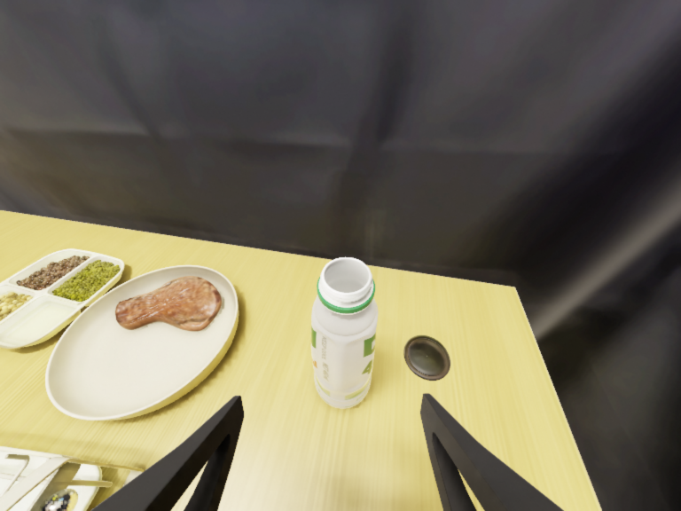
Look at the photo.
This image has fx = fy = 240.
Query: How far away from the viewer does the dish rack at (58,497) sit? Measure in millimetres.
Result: 168 mm
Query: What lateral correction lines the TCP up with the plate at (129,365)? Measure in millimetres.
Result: Left: 261 mm
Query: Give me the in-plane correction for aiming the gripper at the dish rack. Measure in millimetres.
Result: Left: 190 mm; down: 105 mm
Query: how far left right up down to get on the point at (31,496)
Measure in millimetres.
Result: Left: 271 mm; down: 166 mm
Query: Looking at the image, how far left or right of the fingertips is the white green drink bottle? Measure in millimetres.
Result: Right: 7 mm
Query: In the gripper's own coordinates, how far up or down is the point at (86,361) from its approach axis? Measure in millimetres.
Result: Down: 121 mm
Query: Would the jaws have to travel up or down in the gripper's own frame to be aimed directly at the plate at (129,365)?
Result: Down
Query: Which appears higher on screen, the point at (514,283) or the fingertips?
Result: The point at (514,283)
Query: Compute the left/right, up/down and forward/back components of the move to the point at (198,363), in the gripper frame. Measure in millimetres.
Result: Left: 177 mm; down: 124 mm; forward: 158 mm
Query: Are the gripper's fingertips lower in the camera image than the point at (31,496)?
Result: No
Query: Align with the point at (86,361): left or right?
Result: Left
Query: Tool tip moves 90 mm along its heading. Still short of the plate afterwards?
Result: Yes
